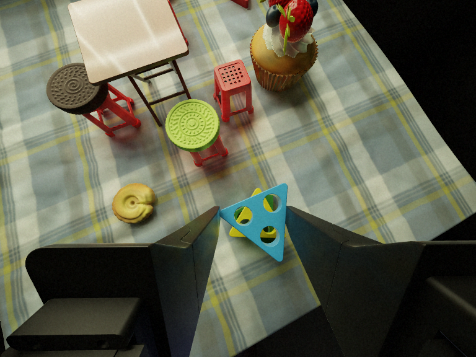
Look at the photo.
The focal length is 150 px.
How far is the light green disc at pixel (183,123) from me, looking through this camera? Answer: Roughly 12.1 cm.
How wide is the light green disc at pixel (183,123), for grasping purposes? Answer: Roughly 4.5 cm.
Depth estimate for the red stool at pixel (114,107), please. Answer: Roughly 14.2 cm.
